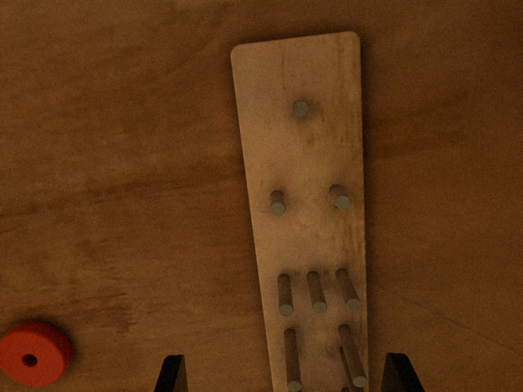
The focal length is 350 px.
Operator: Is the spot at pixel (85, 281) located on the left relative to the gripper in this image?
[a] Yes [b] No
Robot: [a] Yes
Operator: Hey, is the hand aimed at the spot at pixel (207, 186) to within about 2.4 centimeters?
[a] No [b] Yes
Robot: [a] No
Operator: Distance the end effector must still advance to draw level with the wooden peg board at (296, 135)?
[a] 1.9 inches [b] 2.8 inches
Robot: [a] 1.9 inches
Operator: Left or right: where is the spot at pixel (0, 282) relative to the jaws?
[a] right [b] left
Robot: [b] left
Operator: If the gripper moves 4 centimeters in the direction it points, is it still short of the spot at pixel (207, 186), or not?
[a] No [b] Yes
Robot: [b] Yes
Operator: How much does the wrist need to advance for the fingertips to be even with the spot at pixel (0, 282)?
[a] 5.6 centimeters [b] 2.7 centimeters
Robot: [a] 5.6 centimeters
